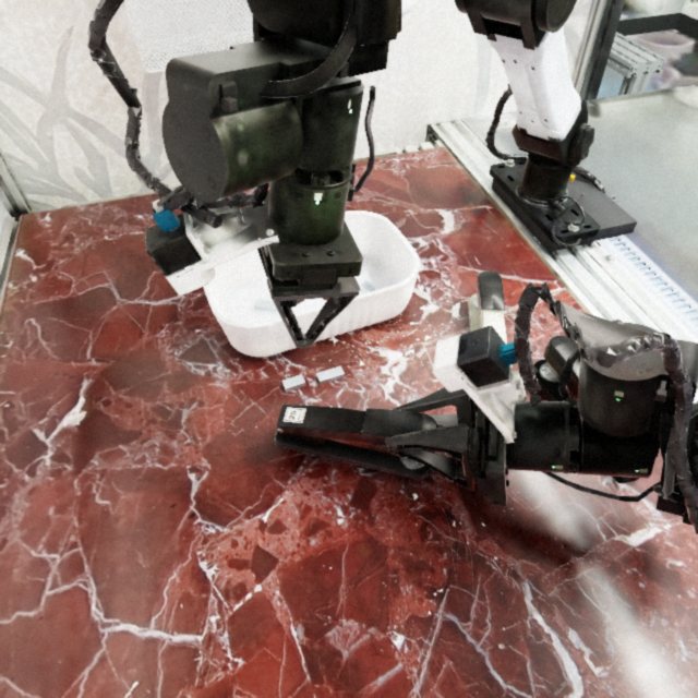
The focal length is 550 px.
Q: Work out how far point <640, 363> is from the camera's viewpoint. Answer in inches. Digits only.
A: 14
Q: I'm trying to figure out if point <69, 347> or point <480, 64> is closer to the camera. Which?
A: point <69, 347>
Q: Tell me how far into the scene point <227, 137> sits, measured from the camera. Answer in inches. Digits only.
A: 11
